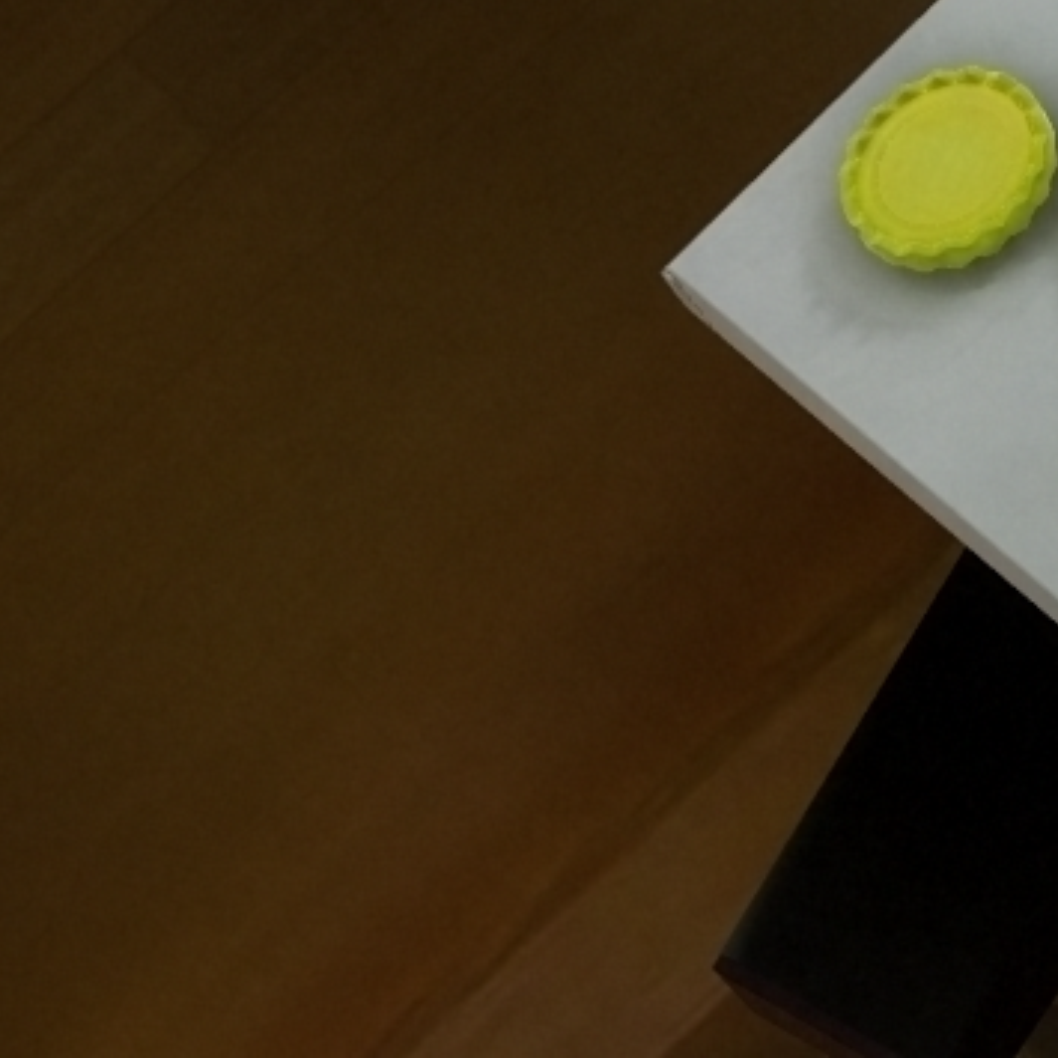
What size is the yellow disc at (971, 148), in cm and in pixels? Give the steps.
Physical size ≈ 3.2 cm
Edges: (864, 242), (1032, 95)
Size in the image = √((1032 − 864)² + (242 − 95)²) = 223 px
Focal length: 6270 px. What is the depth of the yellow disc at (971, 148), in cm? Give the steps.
Depth = focal length × physical size / size in the image = 6270 × 3.2 / 223 = 90.0 cm
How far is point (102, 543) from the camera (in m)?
1.758
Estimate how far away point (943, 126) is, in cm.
90.1
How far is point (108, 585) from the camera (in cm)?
174.9
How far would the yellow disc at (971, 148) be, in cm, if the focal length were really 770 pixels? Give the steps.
Depth = focal length × physical size / size in the image = 770 × 3.2 / 223 = 11.0 cm
